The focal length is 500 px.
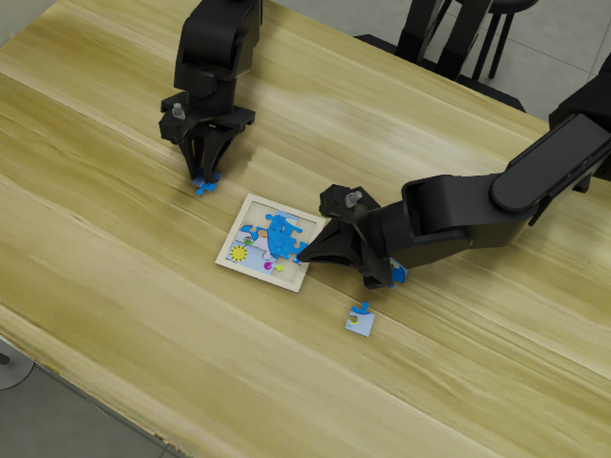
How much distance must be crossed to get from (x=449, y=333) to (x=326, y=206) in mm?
247

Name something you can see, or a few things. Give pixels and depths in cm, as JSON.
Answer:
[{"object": "wooden puzzle board", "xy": [312, 228], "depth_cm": 65.9}, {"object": "stool", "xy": [503, 10], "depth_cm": 133.7}]

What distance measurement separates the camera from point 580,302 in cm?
64.0

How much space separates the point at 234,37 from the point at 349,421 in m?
0.44

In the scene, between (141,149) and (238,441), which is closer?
(238,441)

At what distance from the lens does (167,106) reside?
0.60 meters

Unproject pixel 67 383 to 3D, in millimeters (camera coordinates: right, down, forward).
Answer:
(-592, 383, 1254)

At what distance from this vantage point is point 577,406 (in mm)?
580

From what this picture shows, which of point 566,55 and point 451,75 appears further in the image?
point 566,55

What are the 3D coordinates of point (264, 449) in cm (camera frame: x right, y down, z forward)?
(-4.3, 23.6, 53.8)

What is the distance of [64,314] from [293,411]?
28.9 cm

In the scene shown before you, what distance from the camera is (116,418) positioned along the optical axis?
122.5 cm

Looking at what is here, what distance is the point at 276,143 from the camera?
0.72 m

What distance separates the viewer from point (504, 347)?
0.61 meters

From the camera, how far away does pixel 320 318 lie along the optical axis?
608mm

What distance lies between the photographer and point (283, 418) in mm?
553

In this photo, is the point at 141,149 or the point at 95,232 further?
the point at 141,149

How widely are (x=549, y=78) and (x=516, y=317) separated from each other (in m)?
1.52
